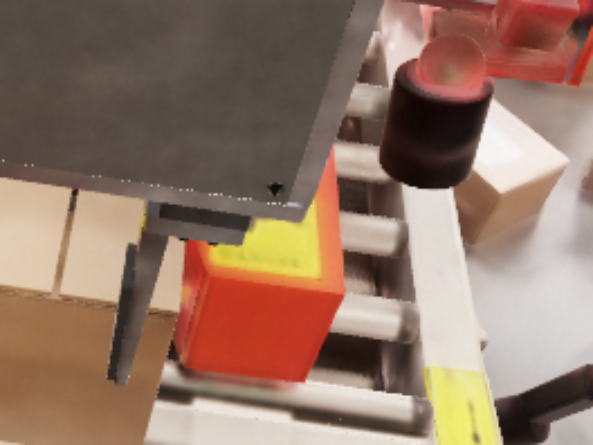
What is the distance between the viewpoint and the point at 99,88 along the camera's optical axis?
0.709 feet

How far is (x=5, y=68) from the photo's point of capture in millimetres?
211

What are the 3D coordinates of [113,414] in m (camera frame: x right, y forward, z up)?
(-0.089, 0.464, -0.094)

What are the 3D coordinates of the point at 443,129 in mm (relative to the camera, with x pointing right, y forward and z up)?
(82, 585, 52)

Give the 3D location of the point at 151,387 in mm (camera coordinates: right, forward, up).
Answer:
(-67, 448, -77)

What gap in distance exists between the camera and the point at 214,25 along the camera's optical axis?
206 millimetres

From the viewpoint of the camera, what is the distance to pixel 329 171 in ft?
1.867

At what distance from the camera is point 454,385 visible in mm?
602

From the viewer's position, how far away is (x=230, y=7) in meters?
0.203

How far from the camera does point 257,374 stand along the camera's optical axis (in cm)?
55.0

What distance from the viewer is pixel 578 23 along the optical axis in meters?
0.595

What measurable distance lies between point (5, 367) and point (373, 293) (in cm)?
35.8

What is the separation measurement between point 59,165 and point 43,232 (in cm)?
20.0

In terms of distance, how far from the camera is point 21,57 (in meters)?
0.210
